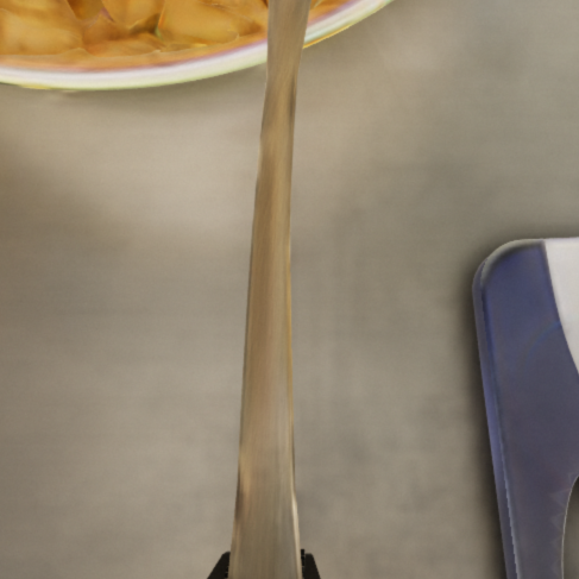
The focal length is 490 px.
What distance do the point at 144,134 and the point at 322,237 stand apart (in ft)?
0.240

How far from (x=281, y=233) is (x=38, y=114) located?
0.146 metres

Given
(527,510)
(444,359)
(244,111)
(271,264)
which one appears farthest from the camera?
(244,111)

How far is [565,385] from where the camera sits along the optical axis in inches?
5.46

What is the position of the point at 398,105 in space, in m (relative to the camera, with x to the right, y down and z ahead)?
(0.040, -0.066, 0.173)

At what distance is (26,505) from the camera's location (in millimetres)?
149

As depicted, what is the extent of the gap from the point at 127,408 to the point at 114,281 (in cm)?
4.1

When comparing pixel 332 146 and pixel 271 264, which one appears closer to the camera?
pixel 271 264

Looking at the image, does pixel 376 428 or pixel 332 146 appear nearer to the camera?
pixel 376 428

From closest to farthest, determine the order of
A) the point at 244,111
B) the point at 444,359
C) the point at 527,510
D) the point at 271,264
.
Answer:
the point at 271,264
the point at 527,510
the point at 444,359
the point at 244,111

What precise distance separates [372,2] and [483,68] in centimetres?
6.9

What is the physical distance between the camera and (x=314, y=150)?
0.171 m

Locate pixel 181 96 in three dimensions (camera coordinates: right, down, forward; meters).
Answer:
(-0.039, -0.070, 0.178)

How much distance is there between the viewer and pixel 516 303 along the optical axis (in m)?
0.145

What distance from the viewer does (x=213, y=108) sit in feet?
0.578

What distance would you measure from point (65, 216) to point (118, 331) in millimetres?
44

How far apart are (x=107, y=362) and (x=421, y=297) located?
10.1 cm

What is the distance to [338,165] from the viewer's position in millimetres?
169

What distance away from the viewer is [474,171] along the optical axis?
0.166 m

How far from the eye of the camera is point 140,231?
0.548 feet

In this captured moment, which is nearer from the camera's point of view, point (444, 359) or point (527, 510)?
point (527, 510)

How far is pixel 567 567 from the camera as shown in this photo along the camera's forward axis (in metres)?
0.138

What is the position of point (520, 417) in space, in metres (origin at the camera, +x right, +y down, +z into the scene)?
(0.065, 0.036, 0.137)
